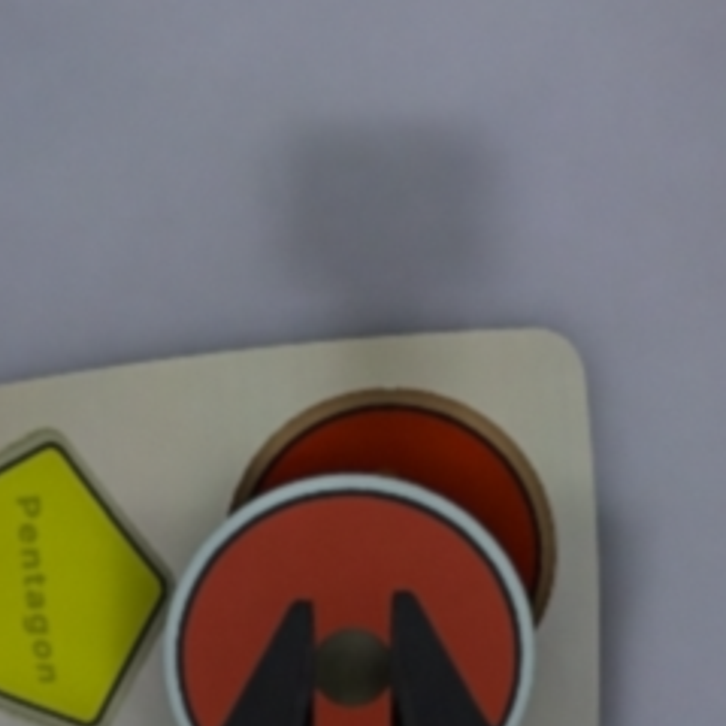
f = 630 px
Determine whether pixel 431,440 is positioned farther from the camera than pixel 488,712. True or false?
True
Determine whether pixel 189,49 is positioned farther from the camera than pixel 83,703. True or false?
True
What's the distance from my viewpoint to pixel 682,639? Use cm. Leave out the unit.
11.7
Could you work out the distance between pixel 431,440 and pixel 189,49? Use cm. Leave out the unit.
11.2
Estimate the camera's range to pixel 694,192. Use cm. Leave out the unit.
13.4
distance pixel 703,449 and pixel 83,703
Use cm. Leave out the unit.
14.8
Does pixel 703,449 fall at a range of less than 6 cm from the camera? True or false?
False
